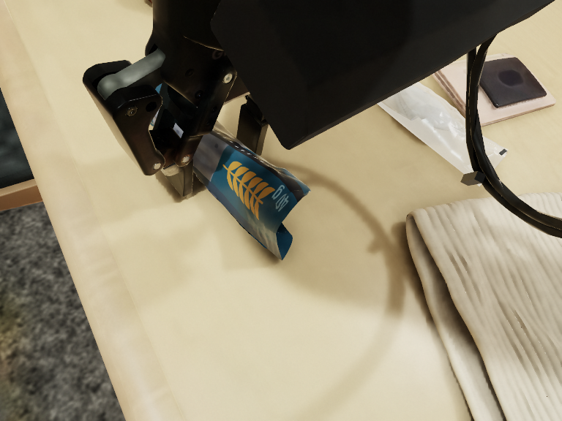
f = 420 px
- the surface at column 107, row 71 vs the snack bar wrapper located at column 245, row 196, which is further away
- Between the snack bar wrapper located at column 245, row 196 and the surface at column 107, row 71, the one that lies farther from the camera is the snack bar wrapper located at column 245, row 196.
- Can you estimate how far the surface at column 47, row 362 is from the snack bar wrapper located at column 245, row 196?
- Taking depth into account, the snack bar wrapper located at column 245, row 196 and the surface at column 47, row 362 are 38.2cm apart.
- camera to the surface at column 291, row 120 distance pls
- From the look of it, the surface at column 291, row 120 is 10.5cm from the camera.
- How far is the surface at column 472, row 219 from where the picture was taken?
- From the look of it, the surface at column 472, row 219 is 30.1cm from the camera.
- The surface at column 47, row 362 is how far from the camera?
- Seen from the camera, the surface at column 47, row 362 lies at a depth of 48.8cm.
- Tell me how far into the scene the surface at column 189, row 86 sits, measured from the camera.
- Measured from the camera, the surface at column 189, row 86 is 20.0cm away.
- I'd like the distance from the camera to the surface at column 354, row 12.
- Relative to the camera, the surface at column 354, row 12 sits at a depth of 10.5cm.
